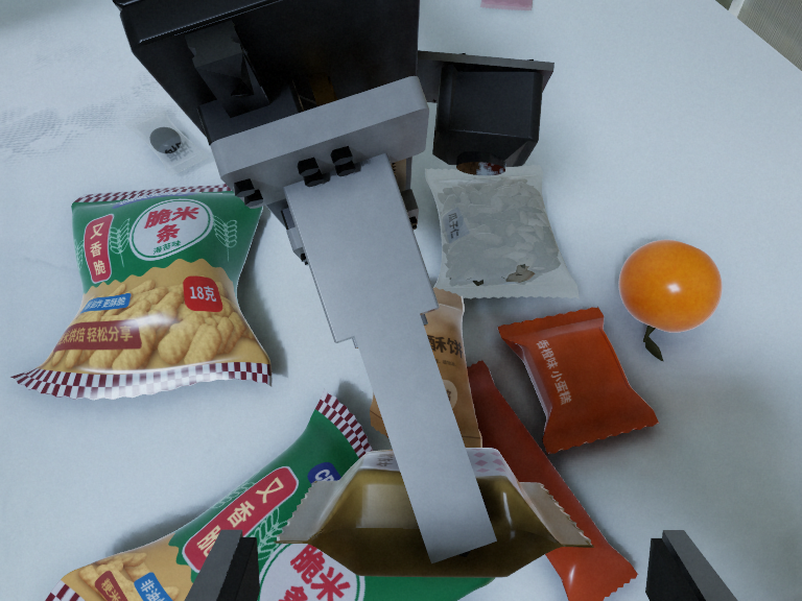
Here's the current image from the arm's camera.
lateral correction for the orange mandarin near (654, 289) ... right 10.4 cm
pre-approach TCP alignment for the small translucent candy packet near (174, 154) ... left 13.9 cm, up 5.7 cm
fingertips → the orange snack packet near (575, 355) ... 19.9 cm
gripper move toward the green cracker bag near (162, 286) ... left 11.6 cm, up 0.7 cm, forward 18.9 cm
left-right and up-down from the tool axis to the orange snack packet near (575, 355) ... right 6.9 cm, down 2.4 cm
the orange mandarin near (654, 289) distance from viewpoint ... 32.6 cm
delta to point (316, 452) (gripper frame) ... left 4.3 cm, down 4.8 cm, forward 14.0 cm
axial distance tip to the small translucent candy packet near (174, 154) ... 29.9 cm
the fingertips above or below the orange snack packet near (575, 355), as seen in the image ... below
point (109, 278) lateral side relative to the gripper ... left
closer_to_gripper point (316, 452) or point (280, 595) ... point (280, 595)
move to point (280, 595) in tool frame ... left 5.1 cm, down 7.5 cm, forward 8.8 cm
